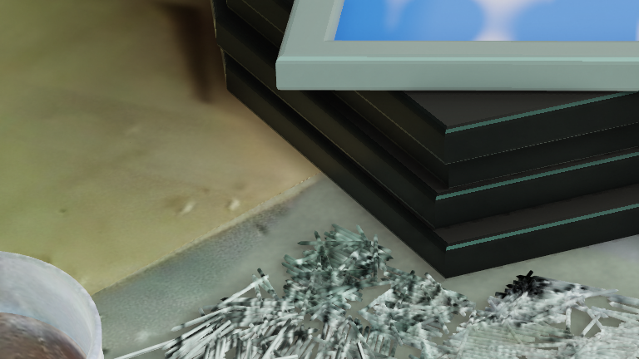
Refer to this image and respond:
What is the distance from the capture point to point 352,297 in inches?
36.82

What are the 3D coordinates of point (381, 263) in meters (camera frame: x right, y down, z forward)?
(0.027, 0.037, 0.950)

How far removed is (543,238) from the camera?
94.7 centimetres

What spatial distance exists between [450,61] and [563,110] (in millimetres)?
52

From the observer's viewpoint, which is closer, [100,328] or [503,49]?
[100,328]

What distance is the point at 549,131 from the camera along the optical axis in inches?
36.09

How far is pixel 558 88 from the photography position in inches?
35.99

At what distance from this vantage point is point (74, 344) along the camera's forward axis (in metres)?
0.829

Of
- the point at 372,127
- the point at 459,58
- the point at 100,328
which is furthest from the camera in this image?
the point at 372,127

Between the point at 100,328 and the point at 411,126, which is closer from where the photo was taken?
the point at 100,328

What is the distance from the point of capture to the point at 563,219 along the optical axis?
946 mm

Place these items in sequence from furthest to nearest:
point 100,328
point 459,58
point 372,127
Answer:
point 372,127 → point 459,58 → point 100,328

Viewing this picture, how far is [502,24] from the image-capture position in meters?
0.936

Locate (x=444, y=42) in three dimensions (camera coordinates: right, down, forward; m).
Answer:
(0.053, -0.058, 0.916)

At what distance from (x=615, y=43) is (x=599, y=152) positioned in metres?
0.055

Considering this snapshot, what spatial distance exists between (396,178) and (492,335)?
0.280 ft

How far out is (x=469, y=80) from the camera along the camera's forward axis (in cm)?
91.3

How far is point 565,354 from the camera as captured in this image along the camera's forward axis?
2.956 ft

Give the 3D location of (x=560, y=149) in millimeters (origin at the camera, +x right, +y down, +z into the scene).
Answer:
(104, -13, 936)

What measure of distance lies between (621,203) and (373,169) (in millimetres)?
110

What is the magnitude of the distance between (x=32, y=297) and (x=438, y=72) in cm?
20.0

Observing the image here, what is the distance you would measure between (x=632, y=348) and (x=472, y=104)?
122 mm
